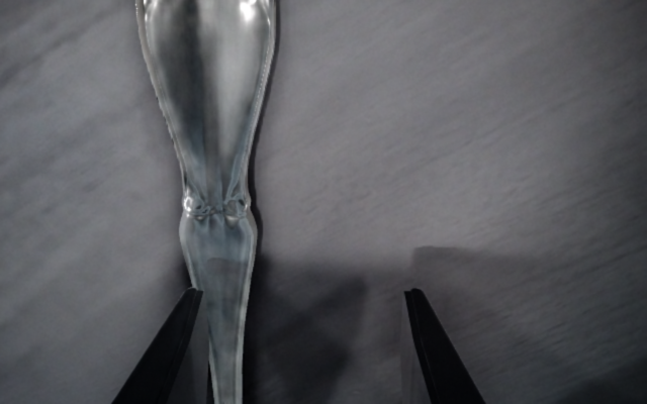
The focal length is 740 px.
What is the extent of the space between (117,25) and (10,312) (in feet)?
0.199

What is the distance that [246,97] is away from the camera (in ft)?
0.351

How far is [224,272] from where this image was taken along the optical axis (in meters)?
0.123

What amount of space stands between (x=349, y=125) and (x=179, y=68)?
1.06 inches

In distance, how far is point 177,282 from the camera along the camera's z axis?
13.0cm

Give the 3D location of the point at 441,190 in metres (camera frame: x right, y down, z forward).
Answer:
(0.019, -0.002, 0.120)

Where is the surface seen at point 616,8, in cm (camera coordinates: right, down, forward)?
(4.1, -2.7, 10.3)

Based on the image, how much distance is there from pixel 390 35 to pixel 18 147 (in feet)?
0.198

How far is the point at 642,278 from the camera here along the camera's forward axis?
129 millimetres

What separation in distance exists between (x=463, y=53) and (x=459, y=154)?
17 mm

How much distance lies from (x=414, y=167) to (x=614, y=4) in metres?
0.037

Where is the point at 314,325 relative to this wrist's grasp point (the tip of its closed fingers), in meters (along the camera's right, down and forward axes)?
(0.001, 0.004, 0.020)

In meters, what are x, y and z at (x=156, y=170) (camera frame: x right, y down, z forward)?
(-0.027, -0.005, 0.118)

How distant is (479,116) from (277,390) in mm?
68

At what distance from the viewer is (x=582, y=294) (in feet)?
0.431

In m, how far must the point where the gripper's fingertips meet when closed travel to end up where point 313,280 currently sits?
0.015

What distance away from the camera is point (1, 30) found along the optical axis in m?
0.105

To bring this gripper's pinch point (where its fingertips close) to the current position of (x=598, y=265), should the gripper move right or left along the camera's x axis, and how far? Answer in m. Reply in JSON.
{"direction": "right", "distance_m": 0.051}

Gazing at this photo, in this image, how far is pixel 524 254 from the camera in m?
0.127

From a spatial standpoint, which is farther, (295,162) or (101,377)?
(101,377)

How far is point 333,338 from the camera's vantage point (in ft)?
0.451

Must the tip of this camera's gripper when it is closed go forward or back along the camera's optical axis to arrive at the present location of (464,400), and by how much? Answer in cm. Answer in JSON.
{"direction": "back", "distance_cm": 2.7}

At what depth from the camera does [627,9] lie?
0.103m

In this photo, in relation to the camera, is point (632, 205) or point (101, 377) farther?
point (101, 377)

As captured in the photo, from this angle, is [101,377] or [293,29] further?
[101,377]
